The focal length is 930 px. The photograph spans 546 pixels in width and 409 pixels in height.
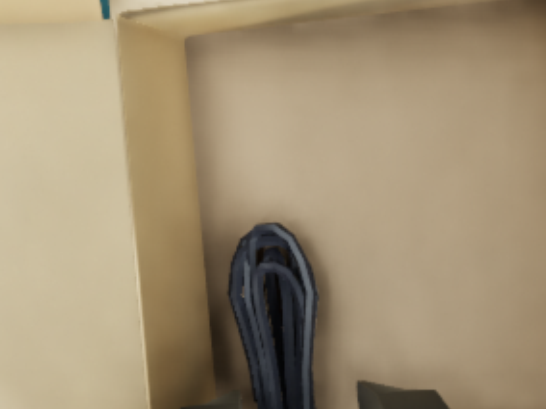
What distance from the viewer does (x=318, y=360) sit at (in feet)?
0.764

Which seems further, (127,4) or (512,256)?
(512,256)

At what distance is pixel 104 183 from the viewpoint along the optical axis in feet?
0.585

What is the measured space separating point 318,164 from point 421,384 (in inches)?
2.26

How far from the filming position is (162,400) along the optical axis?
0.192 metres

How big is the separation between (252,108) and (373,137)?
3.0cm

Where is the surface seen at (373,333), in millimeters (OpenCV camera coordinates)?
(24, 30, 230)

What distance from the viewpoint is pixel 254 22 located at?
0.703ft

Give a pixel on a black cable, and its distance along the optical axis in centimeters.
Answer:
(285, 383), 23.0 centimeters

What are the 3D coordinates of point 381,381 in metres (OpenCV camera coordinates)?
(0.025, 0.042, 0.231)

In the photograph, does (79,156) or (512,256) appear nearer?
(79,156)

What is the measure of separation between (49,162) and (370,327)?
9.4 cm

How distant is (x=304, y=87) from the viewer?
227 millimetres

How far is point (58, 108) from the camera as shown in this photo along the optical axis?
173mm

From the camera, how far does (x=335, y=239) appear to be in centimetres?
22.9

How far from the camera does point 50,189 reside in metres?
0.173

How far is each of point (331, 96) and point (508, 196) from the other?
47 millimetres
